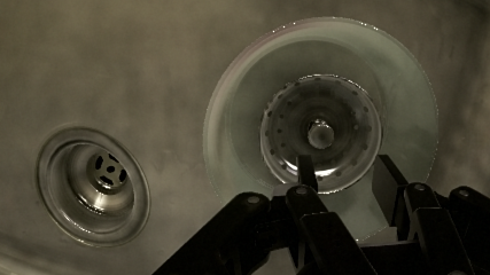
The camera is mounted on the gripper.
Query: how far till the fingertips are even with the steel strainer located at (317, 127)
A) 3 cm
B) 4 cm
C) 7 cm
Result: B
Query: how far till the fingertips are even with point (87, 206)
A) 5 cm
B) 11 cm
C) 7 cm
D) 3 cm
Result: B
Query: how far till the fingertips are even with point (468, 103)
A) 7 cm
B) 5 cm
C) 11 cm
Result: C
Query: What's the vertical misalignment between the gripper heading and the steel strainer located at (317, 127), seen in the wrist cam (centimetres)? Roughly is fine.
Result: 1 cm up.
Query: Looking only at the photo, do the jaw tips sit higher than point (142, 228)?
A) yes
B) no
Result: A
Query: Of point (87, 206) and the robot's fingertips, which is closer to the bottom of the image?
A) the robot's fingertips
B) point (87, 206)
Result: B
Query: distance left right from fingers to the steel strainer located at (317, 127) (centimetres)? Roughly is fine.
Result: 1 cm left.
